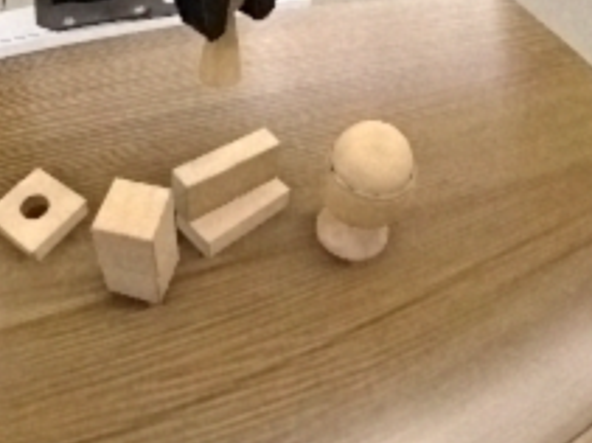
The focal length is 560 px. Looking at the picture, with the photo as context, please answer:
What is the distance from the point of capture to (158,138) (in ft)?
1.171

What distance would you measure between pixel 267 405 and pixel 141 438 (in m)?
0.061

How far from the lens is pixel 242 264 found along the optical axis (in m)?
0.305

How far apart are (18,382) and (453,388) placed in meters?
0.213

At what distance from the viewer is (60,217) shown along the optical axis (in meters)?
0.297

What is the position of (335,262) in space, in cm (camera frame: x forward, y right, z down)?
(31.3, 2.2, 2.3)

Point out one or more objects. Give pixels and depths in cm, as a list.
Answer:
- wooden egg cup (360, 225): 28.6 cm
- wooden cube (122, 231): 23.8 cm
- square block (49, 234): 28.9 cm
- wooden block (231, 169): 29.1 cm

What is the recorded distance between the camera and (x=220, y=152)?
295 mm

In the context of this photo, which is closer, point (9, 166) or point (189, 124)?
point (9, 166)

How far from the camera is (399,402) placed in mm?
264

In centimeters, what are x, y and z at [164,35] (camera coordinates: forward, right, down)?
(43.0, -10.9, -14.8)

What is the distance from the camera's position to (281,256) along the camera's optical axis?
31.2cm

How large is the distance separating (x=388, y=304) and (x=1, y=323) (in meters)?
0.204

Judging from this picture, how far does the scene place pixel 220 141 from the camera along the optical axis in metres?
0.362

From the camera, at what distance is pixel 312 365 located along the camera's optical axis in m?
0.273

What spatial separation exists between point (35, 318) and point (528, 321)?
0.872 ft

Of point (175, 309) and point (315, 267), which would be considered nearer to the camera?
point (175, 309)

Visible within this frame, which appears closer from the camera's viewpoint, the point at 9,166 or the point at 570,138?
the point at 9,166
